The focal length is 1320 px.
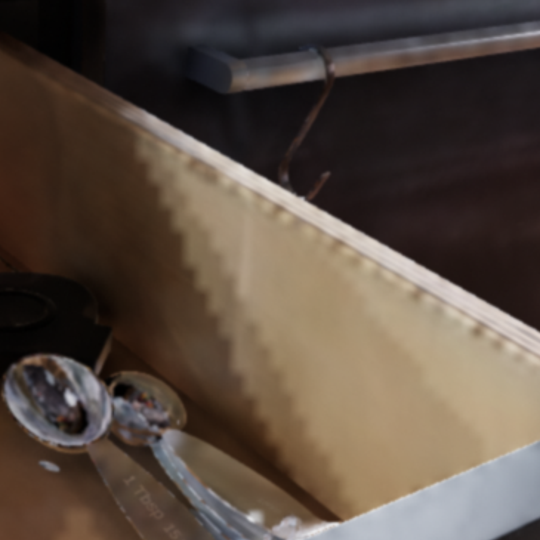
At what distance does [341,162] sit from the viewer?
65.6 cm

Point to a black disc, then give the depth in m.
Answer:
[67,321], 0.483 m

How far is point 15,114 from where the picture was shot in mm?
532

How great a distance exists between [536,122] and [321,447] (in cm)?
38.1

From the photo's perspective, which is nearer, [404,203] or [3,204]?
[3,204]

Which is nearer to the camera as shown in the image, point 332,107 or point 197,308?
point 197,308

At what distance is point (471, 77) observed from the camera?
27.17 inches

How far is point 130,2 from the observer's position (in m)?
0.546

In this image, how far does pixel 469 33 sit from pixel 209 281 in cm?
25.4

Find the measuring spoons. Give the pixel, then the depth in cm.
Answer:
(54, 407), 44.7 cm

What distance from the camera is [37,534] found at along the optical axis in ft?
1.285

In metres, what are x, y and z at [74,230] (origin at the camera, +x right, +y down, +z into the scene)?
(-0.075, -0.016, 0.511)

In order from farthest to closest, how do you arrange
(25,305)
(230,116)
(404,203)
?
(404,203) → (230,116) → (25,305)

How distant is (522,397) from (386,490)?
2.76 inches

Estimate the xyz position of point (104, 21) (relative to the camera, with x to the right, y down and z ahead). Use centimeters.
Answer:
(-6.9, -10.3, 54.3)

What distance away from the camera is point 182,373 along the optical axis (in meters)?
0.467

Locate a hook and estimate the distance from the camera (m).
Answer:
(327, 58), 0.574 m

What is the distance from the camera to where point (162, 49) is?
56.5 cm

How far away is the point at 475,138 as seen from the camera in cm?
71.1

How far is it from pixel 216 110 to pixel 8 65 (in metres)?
0.106
